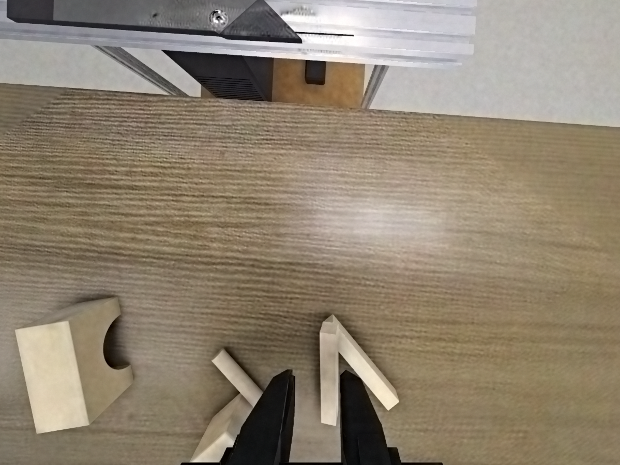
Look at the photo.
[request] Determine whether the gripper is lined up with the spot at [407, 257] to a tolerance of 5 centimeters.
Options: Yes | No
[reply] No
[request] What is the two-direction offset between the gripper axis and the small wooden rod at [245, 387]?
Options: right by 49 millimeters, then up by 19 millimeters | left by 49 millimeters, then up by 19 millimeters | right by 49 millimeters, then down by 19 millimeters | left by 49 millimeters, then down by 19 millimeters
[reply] left by 49 millimeters, then down by 19 millimeters
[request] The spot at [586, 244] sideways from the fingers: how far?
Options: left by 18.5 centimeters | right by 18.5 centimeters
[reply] right by 18.5 centimeters
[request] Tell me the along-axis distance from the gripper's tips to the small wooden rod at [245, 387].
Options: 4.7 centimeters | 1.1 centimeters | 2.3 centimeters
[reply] 2.3 centimeters
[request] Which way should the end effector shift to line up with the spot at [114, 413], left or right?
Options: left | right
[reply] left
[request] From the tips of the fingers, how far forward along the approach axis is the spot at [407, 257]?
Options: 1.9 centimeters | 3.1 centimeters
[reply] 3.1 centimeters
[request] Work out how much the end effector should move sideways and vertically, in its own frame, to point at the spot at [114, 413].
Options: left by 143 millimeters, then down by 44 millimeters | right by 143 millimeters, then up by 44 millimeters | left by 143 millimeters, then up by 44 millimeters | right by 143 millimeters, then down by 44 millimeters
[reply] left by 143 millimeters, then down by 44 millimeters
